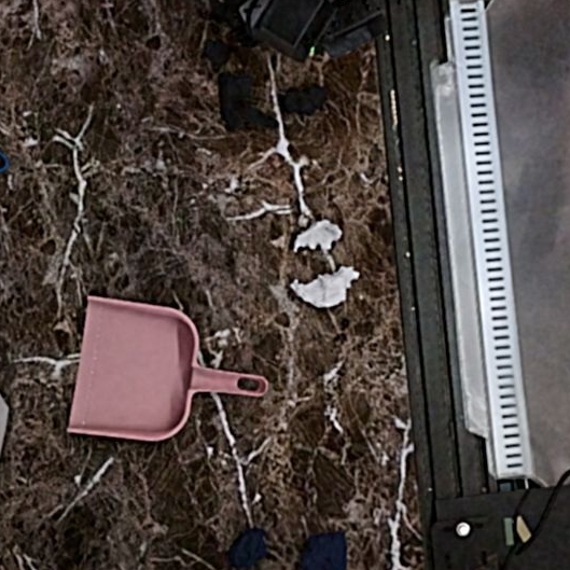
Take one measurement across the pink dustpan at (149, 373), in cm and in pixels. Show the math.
Real size ≈ 20.1 cm
Endpoints: (79, 363), (266, 391)
Apparent size = √((266 − 79)² + (391 − 363)²) = 189 px
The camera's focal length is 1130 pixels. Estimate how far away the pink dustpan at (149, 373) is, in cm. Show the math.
Distance = focal length × real size / apparent size = 1130 × 20.1 / 189 = 120.2 cm
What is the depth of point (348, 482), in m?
1.230
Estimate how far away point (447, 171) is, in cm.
126.3
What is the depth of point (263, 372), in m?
1.224
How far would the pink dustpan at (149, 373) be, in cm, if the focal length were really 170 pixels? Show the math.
Distance = focal length × real size / apparent size = 170 × 20.1 / 189 = 18.1 cm
